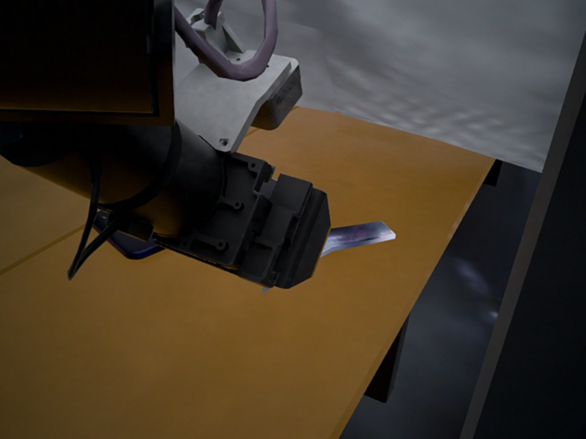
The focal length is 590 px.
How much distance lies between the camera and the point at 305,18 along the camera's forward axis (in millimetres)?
514

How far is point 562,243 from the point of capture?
0.744ft

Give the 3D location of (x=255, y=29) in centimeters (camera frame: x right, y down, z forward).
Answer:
(-3.6, -18.1, 56.5)

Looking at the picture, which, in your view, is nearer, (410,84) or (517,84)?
(517,84)

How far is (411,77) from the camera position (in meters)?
0.54

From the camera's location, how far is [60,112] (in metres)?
0.21

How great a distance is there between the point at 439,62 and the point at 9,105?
0.39 metres

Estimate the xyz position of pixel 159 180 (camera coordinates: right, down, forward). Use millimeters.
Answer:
(-62, -18, 276)

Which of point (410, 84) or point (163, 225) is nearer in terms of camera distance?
point (163, 225)

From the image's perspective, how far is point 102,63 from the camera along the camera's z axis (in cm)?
16.8

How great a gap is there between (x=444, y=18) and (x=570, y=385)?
10.75 inches

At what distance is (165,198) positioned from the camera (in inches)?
11.01

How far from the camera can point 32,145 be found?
0.23m

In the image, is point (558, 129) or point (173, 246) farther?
point (173, 246)

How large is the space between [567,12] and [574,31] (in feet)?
0.07

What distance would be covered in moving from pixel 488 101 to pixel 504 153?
5.26 inches

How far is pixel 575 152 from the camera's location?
0.691ft

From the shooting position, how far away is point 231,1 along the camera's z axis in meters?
0.52

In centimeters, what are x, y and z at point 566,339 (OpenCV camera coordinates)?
(11.3, 5.0, 24.4)

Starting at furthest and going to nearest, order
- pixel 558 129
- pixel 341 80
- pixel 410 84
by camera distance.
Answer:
pixel 341 80 → pixel 410 84 → pixel 558 129

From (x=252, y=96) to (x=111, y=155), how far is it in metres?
0.11

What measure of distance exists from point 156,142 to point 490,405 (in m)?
0.19

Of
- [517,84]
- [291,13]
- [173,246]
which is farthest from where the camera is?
[291,13]
